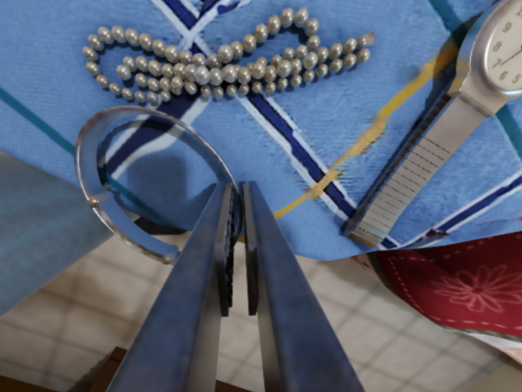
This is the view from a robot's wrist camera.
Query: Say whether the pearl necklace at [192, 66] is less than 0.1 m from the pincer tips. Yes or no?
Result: yes
